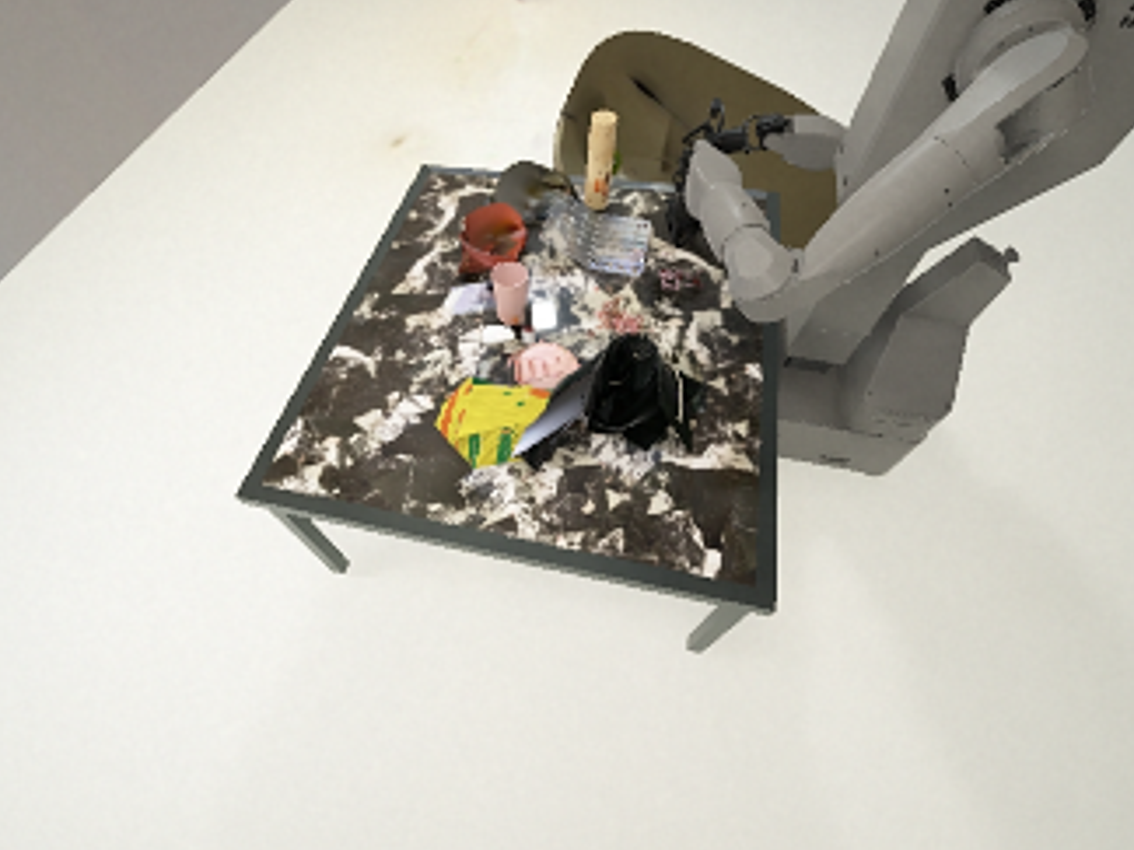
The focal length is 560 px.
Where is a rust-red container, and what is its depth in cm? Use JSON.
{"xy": [484, 239], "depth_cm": 144.3}
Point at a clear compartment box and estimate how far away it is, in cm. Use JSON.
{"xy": [617, 250], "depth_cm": 143.8}
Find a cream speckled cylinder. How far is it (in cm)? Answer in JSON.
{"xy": [596, 173], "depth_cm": 145.6}
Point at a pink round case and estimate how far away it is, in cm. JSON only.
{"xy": [551, 358], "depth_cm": 126.5}
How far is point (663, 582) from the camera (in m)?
1.005
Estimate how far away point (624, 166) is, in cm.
234.8
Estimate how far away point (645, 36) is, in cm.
268.8
